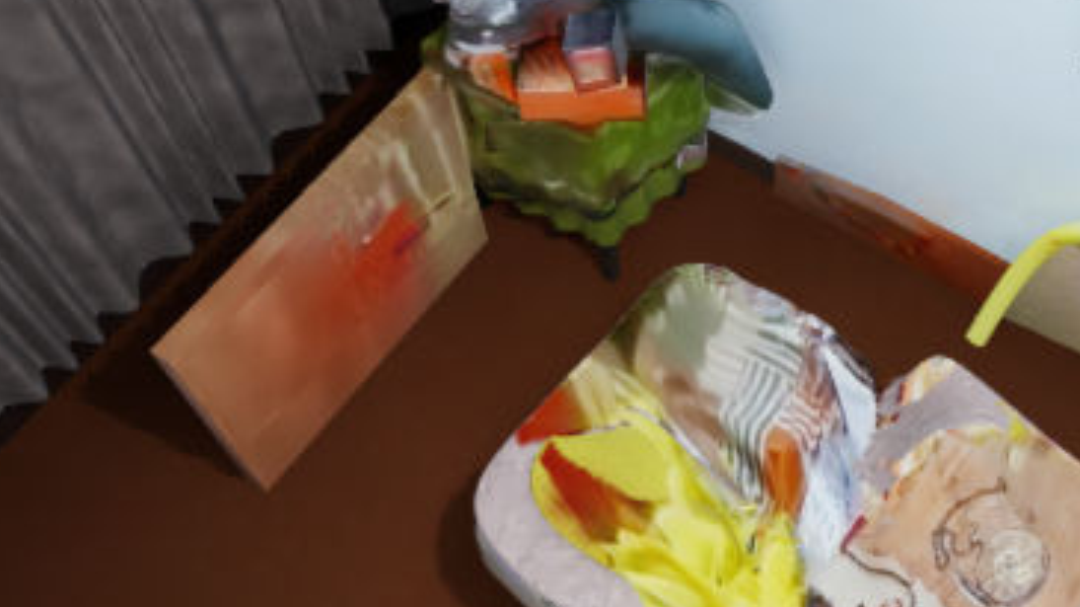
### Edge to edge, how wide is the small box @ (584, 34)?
The span of the small box @ (584, 34) from edge to edge is 0.13 m.

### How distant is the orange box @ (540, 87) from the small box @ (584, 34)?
The small box @ (584, 34) and the orange box @ (540, 87) sit about 0.19 m from each other.

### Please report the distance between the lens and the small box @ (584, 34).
Along the camera's viewing axis, the small box @ (584, 34) is 2.81 m out.

